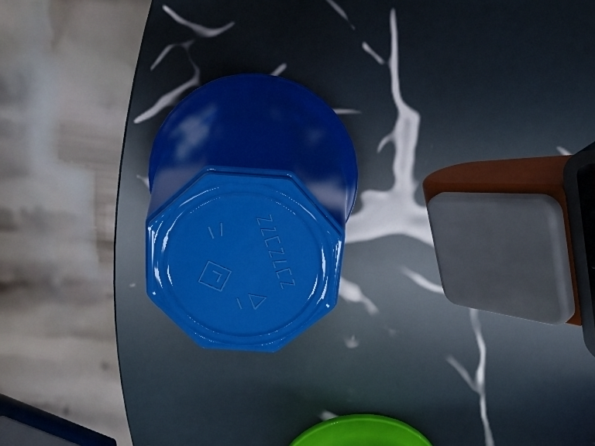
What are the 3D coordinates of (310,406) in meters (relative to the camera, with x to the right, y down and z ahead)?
(0.005, 0.078, 0.236)

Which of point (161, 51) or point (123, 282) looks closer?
point (161, 51)

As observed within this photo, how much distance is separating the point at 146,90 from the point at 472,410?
18.4cm

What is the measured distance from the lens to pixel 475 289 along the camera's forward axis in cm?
10.4

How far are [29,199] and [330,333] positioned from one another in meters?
0.849

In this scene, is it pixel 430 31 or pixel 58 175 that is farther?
pixel 58 175

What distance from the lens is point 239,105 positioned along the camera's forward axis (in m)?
0.168

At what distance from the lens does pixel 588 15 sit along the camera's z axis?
187mm

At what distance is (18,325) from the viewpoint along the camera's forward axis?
39.63 inches

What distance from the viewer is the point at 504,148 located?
0.661 feet

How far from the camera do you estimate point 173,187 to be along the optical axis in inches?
5.07

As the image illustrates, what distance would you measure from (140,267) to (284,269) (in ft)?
0.328

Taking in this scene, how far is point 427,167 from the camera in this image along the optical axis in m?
0.203

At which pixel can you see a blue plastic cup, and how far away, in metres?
(225, 151), 0.131 metres

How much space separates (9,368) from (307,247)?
1.097 m

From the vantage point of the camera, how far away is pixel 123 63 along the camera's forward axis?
2.822 feet

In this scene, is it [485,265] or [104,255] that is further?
[104,255]

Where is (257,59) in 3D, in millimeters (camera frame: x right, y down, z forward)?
(-13, -55, 187)
